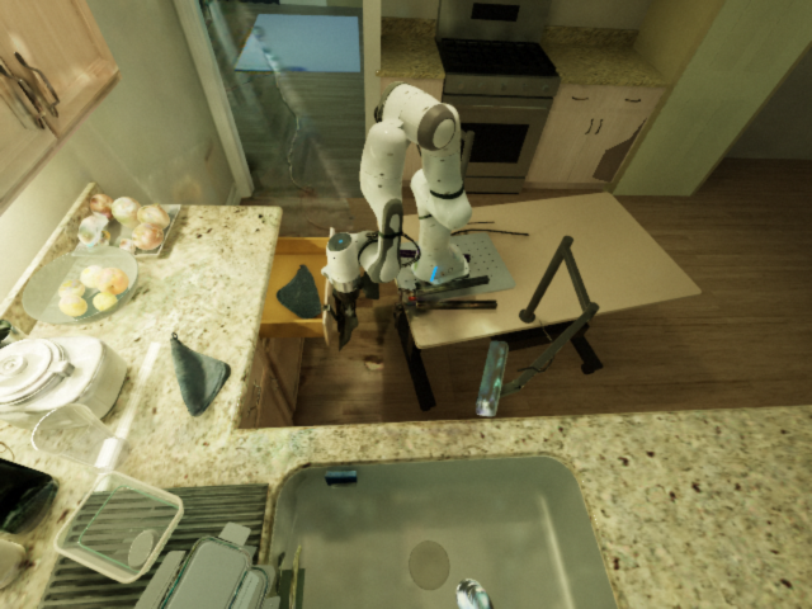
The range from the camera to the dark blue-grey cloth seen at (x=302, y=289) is 1463 mm.
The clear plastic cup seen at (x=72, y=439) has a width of 114 mm.
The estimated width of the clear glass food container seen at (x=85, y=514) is 205 mm.
